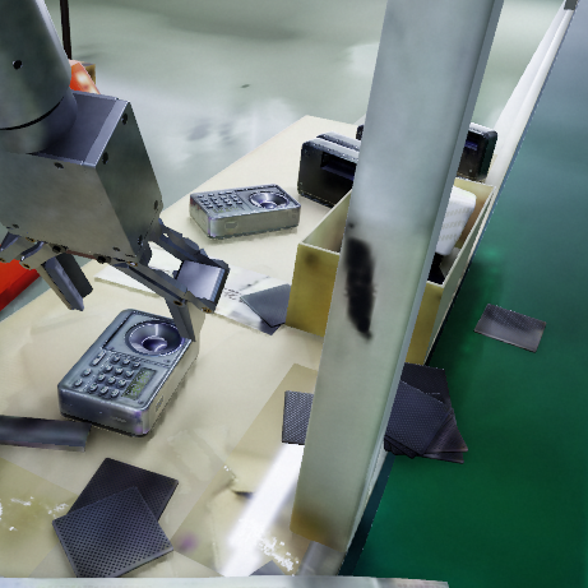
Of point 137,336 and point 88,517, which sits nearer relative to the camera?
point 88,517

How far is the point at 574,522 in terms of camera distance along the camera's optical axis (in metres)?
0.443

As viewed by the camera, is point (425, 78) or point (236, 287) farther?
point (236, 287)

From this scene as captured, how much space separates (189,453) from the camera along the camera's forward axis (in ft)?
1.478

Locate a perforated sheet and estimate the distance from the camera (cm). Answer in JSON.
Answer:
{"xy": [505, 319], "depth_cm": 63.4}

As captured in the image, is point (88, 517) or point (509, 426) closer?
point (88, 517)

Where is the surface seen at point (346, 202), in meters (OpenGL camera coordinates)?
(0.048, 0.088, -0.641)

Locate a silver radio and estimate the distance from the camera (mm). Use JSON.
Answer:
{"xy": [151, 359], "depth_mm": 486}

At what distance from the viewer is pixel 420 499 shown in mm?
442

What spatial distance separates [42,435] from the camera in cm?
43.8

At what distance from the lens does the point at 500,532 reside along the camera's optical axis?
428 millimetres

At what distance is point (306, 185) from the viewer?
81.2cm

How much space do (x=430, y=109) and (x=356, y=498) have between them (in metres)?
0.216

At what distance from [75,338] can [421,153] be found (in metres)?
0.369

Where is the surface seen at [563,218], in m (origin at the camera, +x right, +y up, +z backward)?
(0.324, 0.092, -0.847)

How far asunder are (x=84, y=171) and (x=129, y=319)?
256 mm

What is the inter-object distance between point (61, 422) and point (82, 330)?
0.385 ft

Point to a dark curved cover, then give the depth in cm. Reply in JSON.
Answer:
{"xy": [74, 431], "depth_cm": 44.5}

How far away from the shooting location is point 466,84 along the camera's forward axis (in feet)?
0.824

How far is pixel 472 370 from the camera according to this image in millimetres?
566
